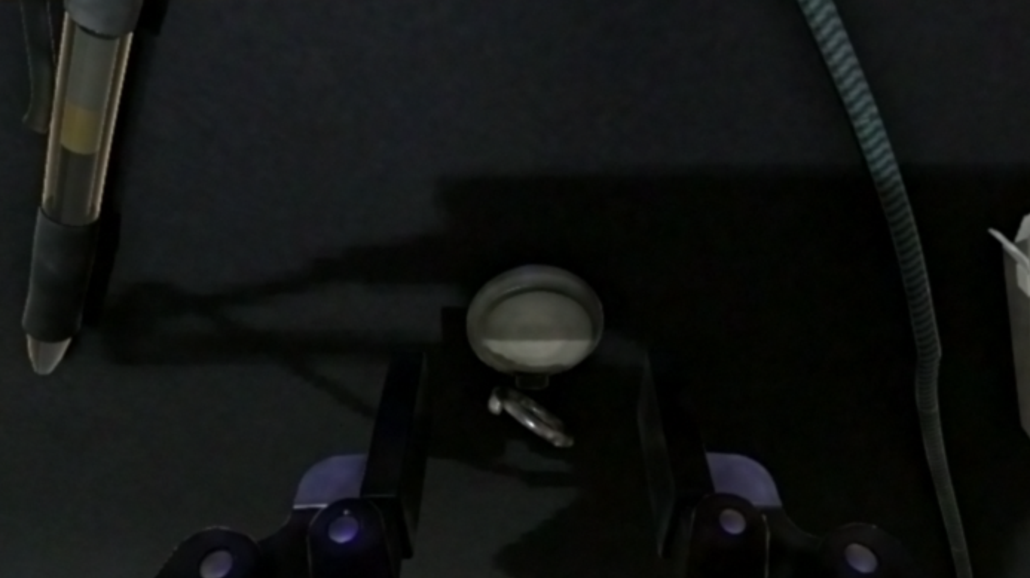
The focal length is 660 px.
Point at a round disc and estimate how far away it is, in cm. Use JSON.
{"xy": [550, 323], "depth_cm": 15.5}
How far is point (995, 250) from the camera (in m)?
0.156
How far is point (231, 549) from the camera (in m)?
0.102
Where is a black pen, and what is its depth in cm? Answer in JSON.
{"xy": [103, 5], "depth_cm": 10.8}
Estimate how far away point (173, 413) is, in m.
0.189
